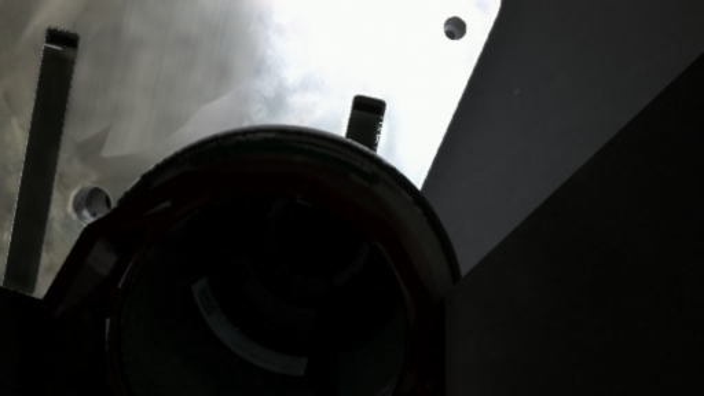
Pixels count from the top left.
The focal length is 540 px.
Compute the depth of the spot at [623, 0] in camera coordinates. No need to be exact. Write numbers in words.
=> Twenty-one centimetres
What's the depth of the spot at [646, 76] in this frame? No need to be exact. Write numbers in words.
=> Twenty-one centimetres
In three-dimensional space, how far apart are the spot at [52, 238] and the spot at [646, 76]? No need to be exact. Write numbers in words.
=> Twenty-three centimetres
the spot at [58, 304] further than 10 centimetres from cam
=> No
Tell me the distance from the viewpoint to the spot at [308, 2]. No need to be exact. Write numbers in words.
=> Nineteen centimetres
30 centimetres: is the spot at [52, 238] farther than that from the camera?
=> No
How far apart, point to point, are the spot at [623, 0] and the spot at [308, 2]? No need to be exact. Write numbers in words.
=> Twelve centimetres
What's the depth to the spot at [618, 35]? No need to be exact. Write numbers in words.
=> Twenty-one centimetres
